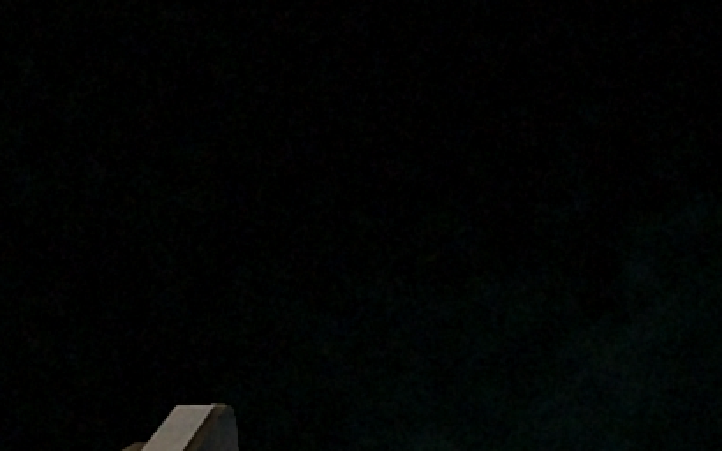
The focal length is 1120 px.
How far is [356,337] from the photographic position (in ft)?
0.79

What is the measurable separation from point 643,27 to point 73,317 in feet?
0.44

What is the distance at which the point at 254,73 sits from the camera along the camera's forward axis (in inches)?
8.55

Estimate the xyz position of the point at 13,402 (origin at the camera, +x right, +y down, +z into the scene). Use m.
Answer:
(-0.077, 0.039, 0.260)

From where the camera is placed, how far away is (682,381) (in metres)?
0.24

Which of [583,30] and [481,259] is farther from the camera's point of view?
[481,259]

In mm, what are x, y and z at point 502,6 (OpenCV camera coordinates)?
(26, -41, 205)

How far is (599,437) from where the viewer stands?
245 mm

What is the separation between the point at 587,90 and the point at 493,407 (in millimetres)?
76

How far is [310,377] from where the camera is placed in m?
0.25

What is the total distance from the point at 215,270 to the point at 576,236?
75mm

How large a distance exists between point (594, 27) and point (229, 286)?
9.3 cm

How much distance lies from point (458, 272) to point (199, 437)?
0.335ft

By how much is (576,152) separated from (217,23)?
0.07m

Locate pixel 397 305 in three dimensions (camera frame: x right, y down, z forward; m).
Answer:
(0.008, 0.017, 0.236)

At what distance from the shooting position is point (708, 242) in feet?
0.72

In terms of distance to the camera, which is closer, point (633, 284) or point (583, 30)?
point (583, 30)

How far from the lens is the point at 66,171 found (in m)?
0.23

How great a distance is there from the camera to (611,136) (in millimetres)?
213

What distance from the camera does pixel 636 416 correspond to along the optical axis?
242mm
